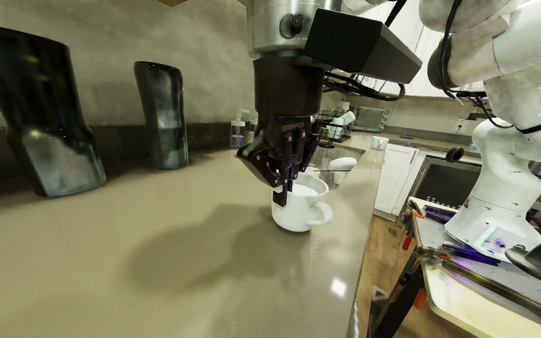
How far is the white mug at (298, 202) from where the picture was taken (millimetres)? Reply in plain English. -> 228 mm, roughly.
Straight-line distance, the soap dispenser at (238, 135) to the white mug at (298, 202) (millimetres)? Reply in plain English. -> About 539 mm.
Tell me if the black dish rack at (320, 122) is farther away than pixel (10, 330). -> Yes.
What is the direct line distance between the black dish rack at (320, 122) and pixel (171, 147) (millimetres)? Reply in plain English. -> Estimated: 994 mm.
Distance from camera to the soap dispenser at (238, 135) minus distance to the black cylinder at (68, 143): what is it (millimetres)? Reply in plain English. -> Close to 415 mm.
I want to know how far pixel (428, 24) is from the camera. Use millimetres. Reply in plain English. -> Estimated at 278 mm.
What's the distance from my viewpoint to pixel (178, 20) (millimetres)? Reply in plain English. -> I'd say 517 mm.
